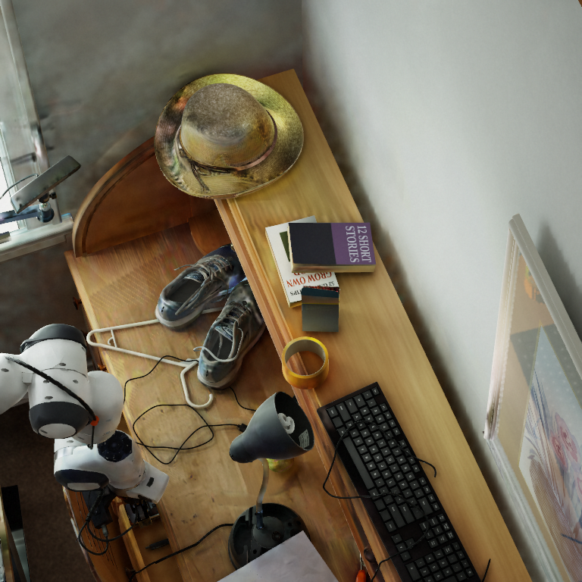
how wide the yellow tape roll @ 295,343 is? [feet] Approximately 0.3 feet.
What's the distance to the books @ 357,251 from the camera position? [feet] That's 13.0 feet.
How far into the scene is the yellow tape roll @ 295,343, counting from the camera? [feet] Depth: 12.6 feet.
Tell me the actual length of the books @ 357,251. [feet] I'd put the books @ 357,251 at 0.6 feet.
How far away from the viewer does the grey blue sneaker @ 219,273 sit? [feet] Somewhere near 14.3 feet.
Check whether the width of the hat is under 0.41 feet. nope
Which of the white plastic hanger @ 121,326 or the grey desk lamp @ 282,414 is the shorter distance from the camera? The closer one is the grey desk lamp.
